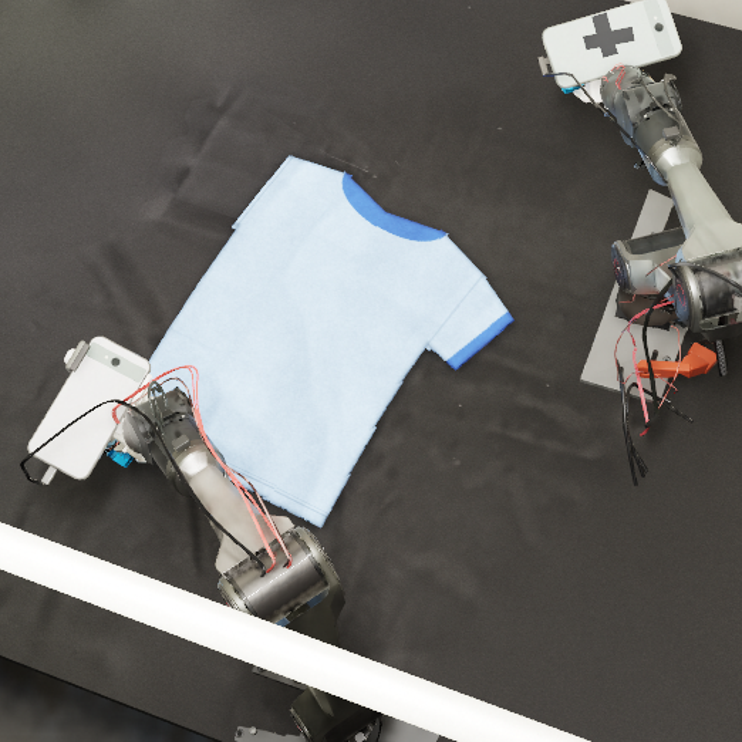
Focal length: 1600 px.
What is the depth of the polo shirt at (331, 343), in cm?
210.3
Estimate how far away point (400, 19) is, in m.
2.181
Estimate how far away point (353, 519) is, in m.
1.909
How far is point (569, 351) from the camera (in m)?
1.980
